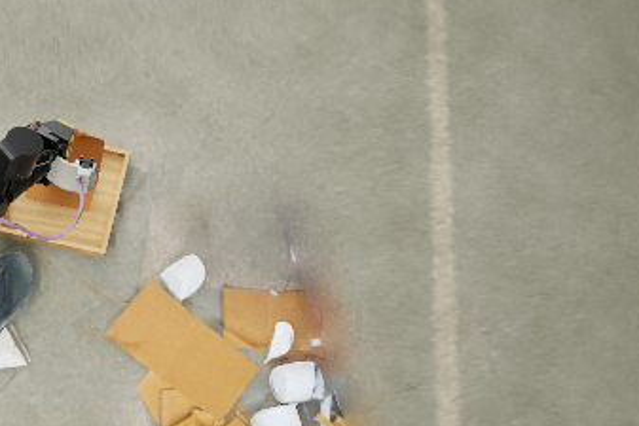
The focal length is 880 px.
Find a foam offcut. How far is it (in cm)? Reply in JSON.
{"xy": [186, 275], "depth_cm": 157.9}
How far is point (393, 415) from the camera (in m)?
1.537
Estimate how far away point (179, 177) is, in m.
1.691
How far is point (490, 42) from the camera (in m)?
1.950
